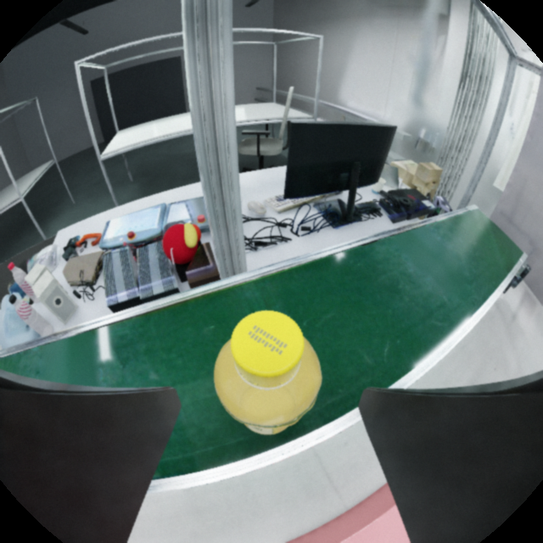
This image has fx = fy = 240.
Input: Tell me the distance between the camera and the red plush toy at pixel (184, 251).
Output: 661 millimeters
Input: Which is closer to the camera if you compare the yellow drink bottle at pixel (246, 400) and the carton at pixel (47, 285)?
Output: the yellow drink bottle
Input: Is point (181, 456) or the teach pendant at pixel (142, 233) the nearer one?
Output: point (181, 456)
Input: How far is the monitor at pixel (327, 157) from me, looking through this camera?
Output: 769 millimeters
Input: Please determine how far apart point (107, 445) and the yellow drink bottle at pixel (246, 400) are.
Output: 79 millimeters
